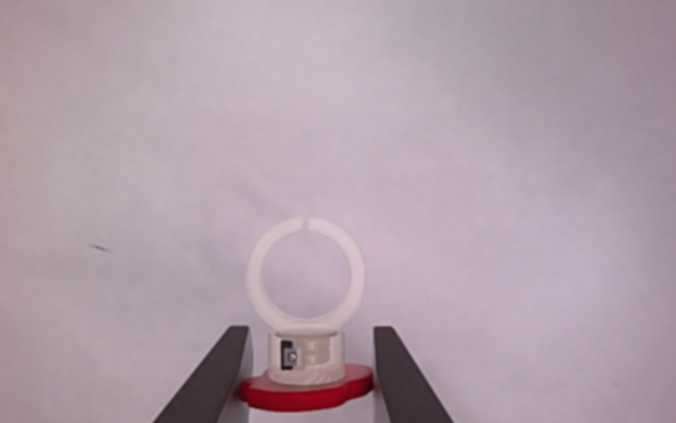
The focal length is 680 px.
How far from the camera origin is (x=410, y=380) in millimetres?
118

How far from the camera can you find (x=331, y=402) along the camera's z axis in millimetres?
118

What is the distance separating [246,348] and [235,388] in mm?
11

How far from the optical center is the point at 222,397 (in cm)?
11.4

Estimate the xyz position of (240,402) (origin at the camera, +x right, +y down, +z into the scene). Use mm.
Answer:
(-18, 35, 124)

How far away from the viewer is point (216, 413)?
0.364ft

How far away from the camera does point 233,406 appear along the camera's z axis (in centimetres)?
11.9

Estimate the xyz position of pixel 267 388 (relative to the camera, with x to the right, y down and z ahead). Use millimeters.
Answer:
(-12, 31, 119)

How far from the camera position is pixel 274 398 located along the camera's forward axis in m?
0.12

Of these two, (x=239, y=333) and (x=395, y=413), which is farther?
(x=239, y=333)

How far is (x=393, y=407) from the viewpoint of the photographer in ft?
0.37

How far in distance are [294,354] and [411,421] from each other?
0.95 inches

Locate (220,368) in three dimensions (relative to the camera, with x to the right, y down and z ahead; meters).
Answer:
(-0.021, 0.028, 0.122)

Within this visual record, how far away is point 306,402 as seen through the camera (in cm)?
11.6

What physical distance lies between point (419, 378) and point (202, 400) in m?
0.04

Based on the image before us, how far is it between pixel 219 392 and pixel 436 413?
0.120ft

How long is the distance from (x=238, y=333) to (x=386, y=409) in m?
0.04

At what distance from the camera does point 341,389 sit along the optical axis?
0.12 meters
